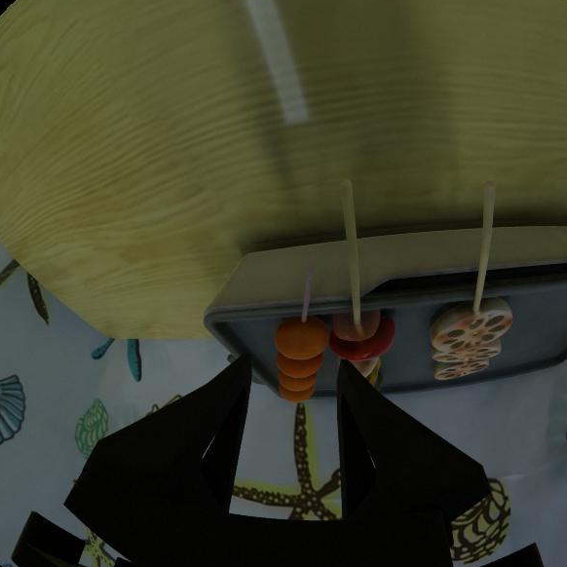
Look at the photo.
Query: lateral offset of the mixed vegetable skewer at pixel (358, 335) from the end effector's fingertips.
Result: 32 mm to the right
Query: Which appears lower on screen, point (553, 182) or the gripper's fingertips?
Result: the gripper's fingertips
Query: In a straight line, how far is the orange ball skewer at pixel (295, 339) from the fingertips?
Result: 30 mm
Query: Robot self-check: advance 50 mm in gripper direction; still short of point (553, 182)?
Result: yep
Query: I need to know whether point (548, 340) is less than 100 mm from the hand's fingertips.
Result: nope
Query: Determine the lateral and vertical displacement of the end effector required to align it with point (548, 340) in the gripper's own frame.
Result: 252 mm to the right, 49 mm down
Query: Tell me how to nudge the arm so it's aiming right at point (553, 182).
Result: 189 mm to the right, 94 mm up
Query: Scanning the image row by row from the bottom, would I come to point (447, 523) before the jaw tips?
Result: yep
